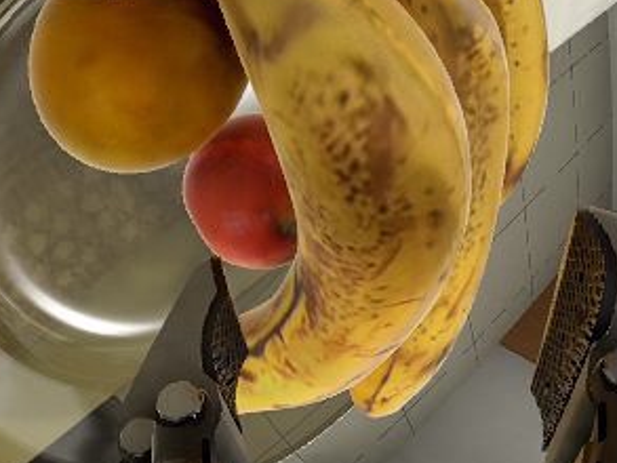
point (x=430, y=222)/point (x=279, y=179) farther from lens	Point (x=279, y=179).
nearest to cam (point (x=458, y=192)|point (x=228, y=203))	Point (x=458, y=192).
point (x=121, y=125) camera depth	143 millimetres.
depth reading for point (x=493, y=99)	160 millimetres.
